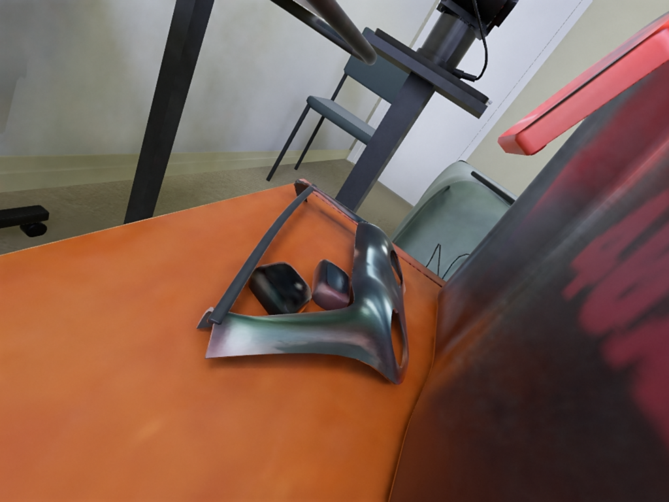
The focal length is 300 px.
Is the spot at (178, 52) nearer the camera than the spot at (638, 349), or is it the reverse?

the spot at (638, 349)

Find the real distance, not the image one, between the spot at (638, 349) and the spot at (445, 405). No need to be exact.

5 centimetres

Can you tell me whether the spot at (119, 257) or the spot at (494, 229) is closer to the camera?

the spot at (119, 257)

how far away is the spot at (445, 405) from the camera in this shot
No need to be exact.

8 centimetres

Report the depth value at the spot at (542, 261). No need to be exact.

10 centimetres

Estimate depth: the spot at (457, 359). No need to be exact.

10 centimetres

